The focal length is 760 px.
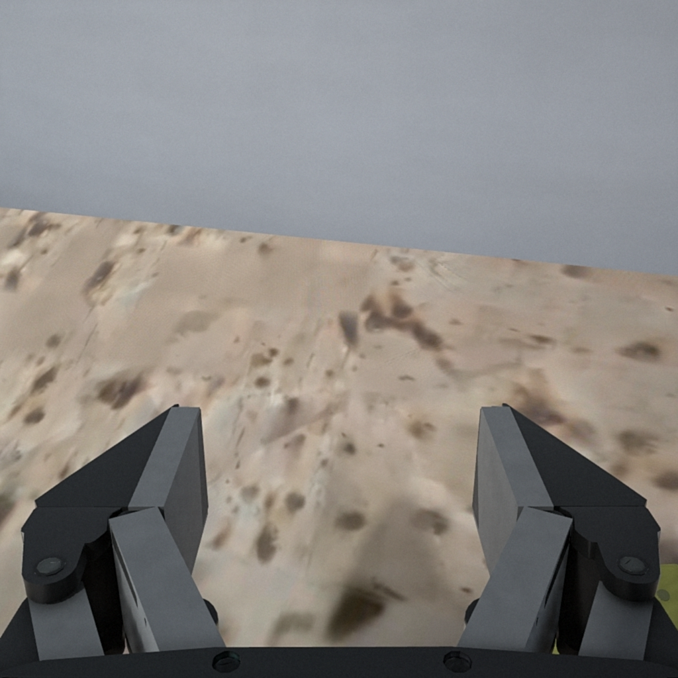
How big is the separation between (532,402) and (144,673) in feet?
0.805

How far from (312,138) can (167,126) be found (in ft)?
0.229

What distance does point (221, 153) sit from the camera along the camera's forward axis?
0.362m

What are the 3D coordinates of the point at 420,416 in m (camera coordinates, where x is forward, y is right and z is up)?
(0.299, 0.032, -0.031)

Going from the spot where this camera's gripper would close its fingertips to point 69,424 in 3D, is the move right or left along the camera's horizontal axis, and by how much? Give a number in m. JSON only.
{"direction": "left", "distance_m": 0.107}

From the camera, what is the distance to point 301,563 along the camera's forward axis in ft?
0.834

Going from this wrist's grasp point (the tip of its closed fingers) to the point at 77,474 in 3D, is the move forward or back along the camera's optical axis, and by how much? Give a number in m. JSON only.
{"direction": "back", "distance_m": 0.033}

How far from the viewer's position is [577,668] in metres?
0.079

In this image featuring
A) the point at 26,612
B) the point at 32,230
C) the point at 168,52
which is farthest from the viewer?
the point at 32,230

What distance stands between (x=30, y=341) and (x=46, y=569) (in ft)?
0.799

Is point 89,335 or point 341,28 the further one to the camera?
point 89,335

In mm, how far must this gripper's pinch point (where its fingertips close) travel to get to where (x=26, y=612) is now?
76

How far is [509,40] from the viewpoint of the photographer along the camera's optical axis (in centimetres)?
30.0

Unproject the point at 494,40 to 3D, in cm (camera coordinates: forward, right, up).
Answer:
(30.1, 6.2, 11.8)

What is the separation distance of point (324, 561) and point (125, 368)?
126 mm

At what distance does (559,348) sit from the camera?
325 mm

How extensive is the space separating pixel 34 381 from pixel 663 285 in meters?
0.284

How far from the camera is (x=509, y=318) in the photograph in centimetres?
34.0

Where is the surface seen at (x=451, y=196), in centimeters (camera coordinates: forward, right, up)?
(35.3, 5.2, 6.6)

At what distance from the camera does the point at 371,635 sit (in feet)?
0.773

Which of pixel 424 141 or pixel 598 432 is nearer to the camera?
pixel 598 432

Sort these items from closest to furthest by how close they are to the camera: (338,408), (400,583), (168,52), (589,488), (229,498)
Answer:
1. (589,488)
2. (400,583)
3. (229,498)
4. (338,408)
5. (168,52)

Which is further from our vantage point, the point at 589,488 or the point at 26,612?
the point at 589,488

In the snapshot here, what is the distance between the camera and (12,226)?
400 mm

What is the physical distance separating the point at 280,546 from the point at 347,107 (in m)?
0.188

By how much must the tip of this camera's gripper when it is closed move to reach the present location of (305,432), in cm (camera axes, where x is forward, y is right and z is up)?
(12.3, -1.3, -1.1)

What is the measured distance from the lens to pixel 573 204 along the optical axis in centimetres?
34.4
